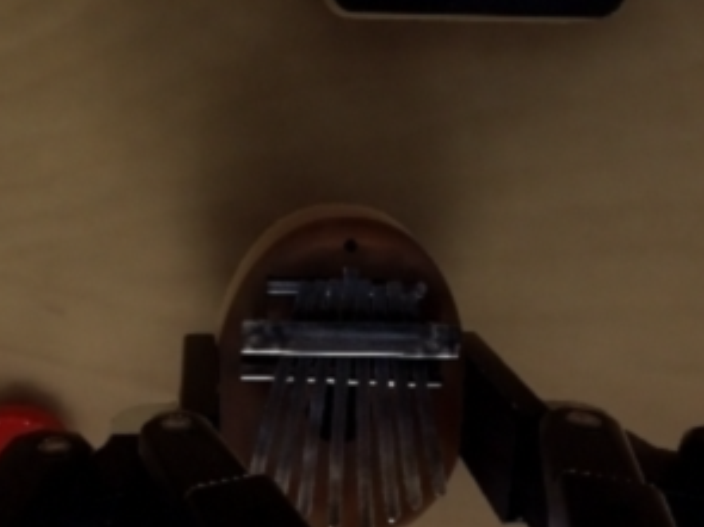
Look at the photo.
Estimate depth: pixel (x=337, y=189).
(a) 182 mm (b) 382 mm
a
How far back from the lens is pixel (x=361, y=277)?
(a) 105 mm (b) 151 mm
b
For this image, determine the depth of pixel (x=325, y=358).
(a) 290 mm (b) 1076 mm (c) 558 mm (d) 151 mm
d
